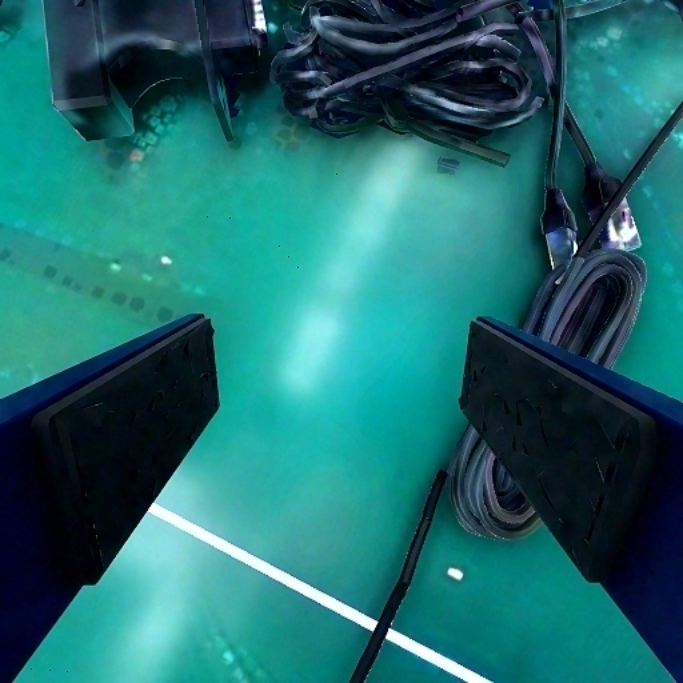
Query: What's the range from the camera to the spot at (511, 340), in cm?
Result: 6.8 centimetres
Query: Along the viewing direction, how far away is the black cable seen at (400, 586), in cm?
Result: 10.8 centimetres
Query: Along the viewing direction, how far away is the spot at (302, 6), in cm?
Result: 14.6 centimetres
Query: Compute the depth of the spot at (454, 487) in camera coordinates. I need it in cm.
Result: 12.4 centimetres
